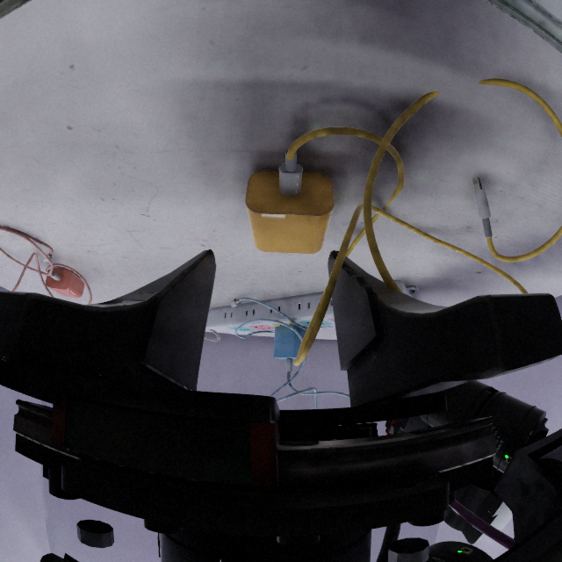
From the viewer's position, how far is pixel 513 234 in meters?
0.166

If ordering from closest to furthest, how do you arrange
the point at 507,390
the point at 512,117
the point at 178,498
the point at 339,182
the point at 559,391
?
the point at 178,498 → the point at 512,117 → the point at 339,182 → the point at 559,391 → the point at 507,390

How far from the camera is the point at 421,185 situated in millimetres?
136

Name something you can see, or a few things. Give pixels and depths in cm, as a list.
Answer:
- yellow plug (304, 219): 12.9 cm
- pink cable (31, 238): 20.3 cm
- yellow cable (317, 318): 11.2 cm

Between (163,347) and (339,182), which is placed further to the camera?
(339,182)

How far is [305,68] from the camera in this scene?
81 mm

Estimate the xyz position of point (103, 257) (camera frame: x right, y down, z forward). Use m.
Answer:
(-0.186, -0.024, 0.255)

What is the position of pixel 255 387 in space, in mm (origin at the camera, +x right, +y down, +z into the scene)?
(-65, 268, 675)

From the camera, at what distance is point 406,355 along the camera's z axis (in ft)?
0.209

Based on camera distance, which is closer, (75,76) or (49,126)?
(75,76)

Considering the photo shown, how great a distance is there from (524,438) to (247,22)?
0.267m

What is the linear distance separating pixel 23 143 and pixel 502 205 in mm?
291

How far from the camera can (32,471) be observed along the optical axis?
1.595 feet

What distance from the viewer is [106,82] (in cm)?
7.9

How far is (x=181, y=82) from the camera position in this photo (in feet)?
0.279

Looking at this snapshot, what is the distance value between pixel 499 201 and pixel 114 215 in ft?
0.858

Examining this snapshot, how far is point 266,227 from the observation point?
13.9 centimetres

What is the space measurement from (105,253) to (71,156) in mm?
146
